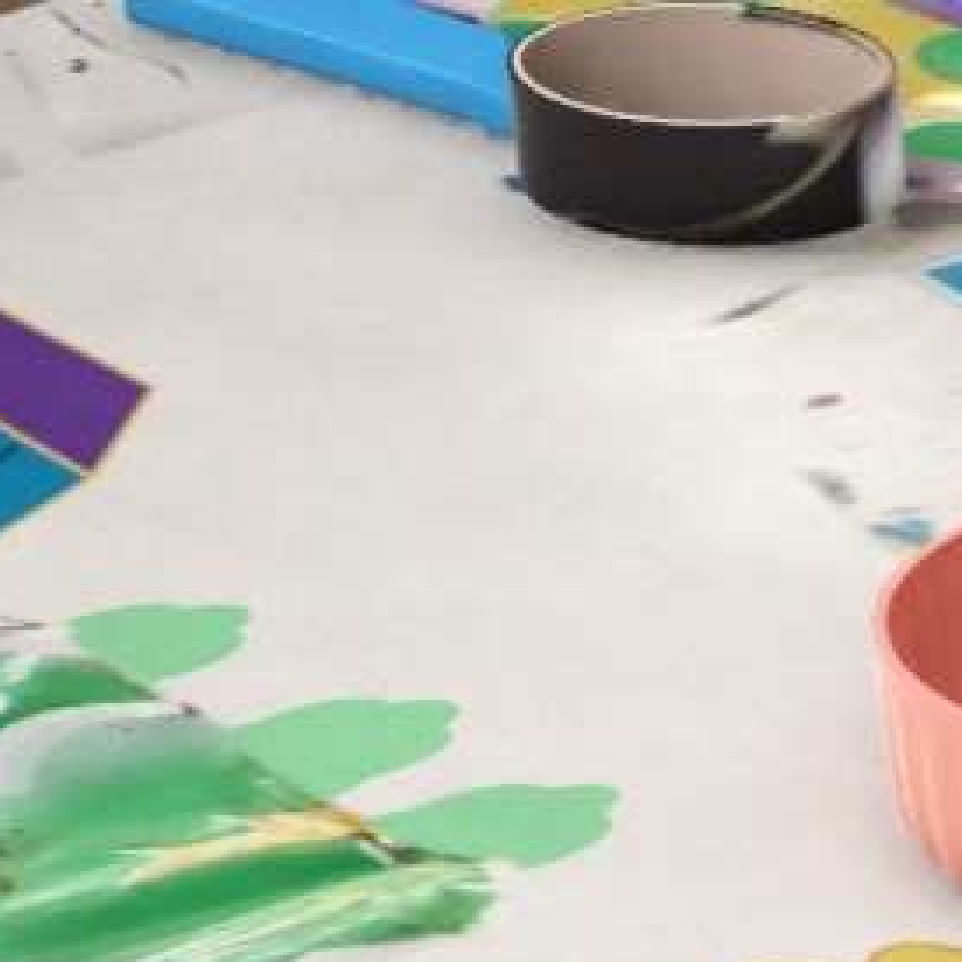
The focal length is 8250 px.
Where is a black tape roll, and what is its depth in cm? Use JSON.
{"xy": [788, 103], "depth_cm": 131.7}
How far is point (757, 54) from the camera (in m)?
1.31
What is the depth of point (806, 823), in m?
1.09
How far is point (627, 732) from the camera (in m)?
1.12
